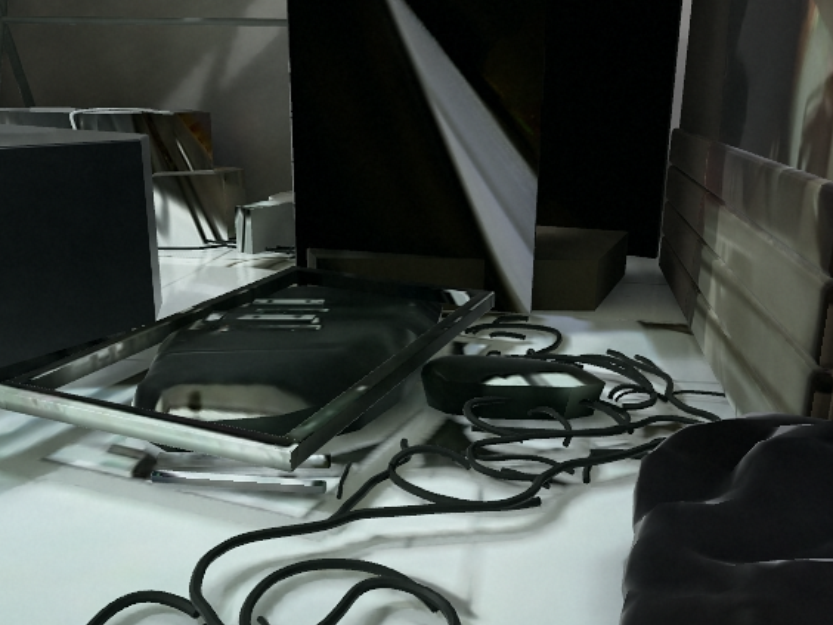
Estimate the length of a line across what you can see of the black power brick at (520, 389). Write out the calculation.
Real size ≈ 16.9 cm
Edges: (422, 382), (600, 395)
Size in pixels = sqrt((600 - 422)^2 + (395 - 382)^2) = 178 px
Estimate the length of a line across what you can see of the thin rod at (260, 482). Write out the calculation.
Real size ≈ 13.8 cm
Edges: (150, 476), (326, 487)
Size in pixels = sqrt((326 - 150)^2 + (487 - 476)^2) = 176 px
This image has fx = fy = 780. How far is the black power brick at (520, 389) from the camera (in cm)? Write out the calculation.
Distance from the camera = focal length * real size / size in pixels = 780 * 16.9 / 178 = 74.1 cm
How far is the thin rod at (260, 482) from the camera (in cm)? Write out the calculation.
Distance from the camera = focal length * real size / size in pixels = 780 * 13.8 / 176 = 61.2 cm
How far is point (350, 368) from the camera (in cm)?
70.9
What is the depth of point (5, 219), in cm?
73.5
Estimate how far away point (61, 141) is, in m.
0.80
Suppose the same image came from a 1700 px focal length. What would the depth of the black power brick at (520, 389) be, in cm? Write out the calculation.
Distance from the camera = focal length * real size / size in pixels = 1700 * 16.9 / 178 = 161.4 cm
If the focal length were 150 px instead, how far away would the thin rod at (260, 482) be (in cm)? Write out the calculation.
Distance from the camera = focal length * real size / size in pixels = 150 * 13.8 / 176 = 11.8 cm
